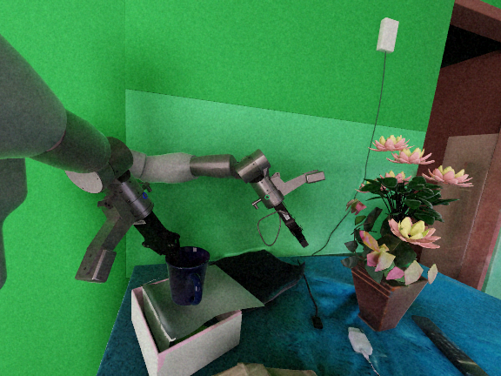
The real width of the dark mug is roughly 7.8cm.
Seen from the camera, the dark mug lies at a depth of 49.2cm.
